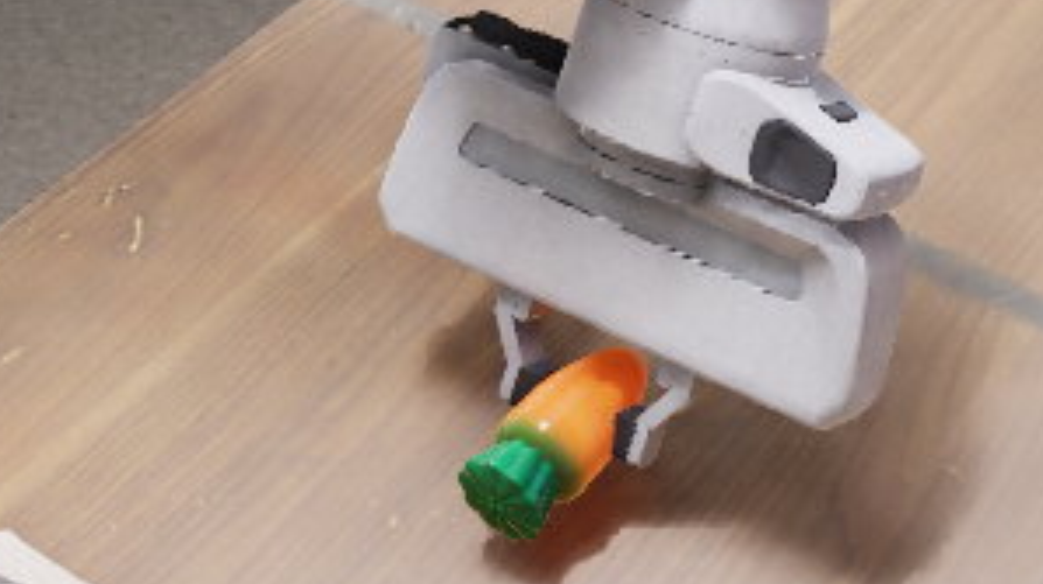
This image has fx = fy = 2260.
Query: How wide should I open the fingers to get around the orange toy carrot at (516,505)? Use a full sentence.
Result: To fit around the orange toy carrot at (516,505), the fingers should spread 3.9 centimetres.
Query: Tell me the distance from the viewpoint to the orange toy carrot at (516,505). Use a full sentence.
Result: From the lens, the orange toy carrot at (516,505) is about 80.5 centimetres away.
